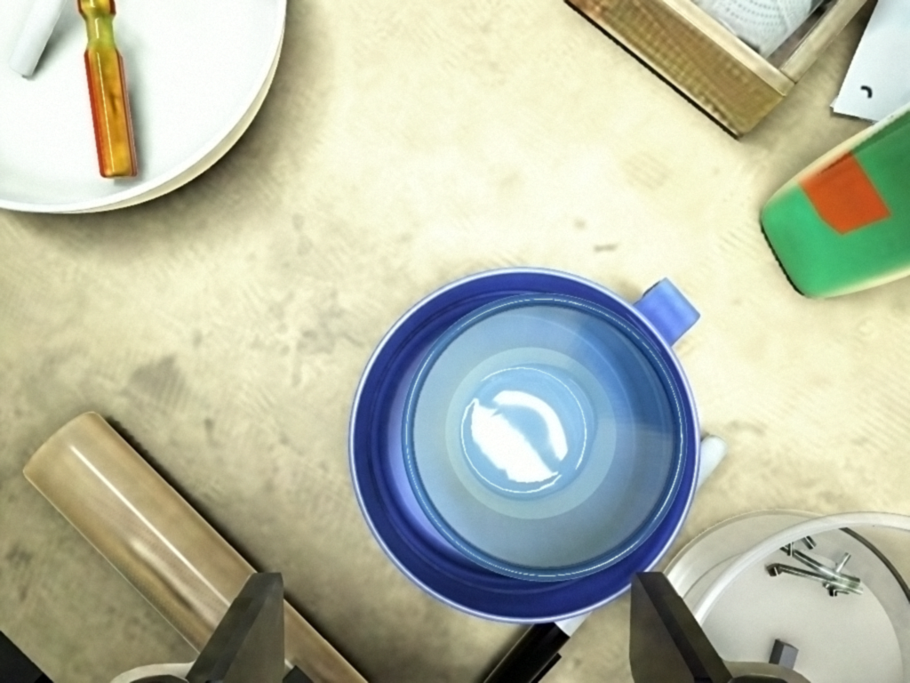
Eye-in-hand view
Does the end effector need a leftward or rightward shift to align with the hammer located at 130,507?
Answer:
Going by the photo, left.
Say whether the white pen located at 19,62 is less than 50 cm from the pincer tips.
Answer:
yes
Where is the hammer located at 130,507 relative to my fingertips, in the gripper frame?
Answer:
It's 10.8 cm to the left, 1.4 cm down and 9.3 cm forward.
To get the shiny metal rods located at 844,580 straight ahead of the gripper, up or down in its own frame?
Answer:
For pointing at the shiny metal rods located at 844,580, the required vertical shift in the tool frame is down.
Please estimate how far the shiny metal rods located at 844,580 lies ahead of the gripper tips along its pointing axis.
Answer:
The shiny metal rods located at 844,580: 10.4 cm.
